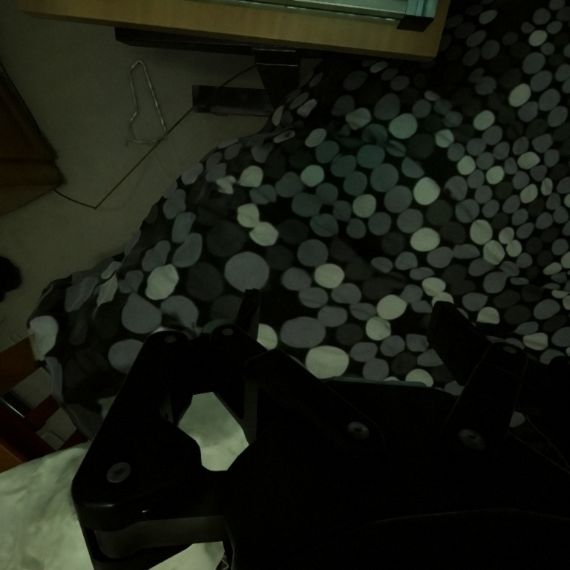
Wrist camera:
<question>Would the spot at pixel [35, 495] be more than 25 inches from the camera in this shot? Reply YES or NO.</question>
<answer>NO</answer>
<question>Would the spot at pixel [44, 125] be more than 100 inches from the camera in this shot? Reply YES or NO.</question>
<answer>NO</answer>
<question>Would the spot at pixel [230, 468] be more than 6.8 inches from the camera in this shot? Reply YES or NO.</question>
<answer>NO</answer>
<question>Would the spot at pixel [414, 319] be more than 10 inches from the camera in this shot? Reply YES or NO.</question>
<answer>YES</answer>
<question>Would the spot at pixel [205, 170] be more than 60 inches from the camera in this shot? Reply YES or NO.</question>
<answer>NO</answer>
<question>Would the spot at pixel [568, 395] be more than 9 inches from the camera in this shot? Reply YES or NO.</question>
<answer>NO</answer>
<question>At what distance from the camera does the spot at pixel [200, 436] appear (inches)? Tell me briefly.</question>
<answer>15.6 inches from the camera.</answer>
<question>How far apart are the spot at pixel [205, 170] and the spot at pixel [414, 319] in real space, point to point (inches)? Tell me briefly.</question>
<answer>Straight line: 22.0 inches.</answer>
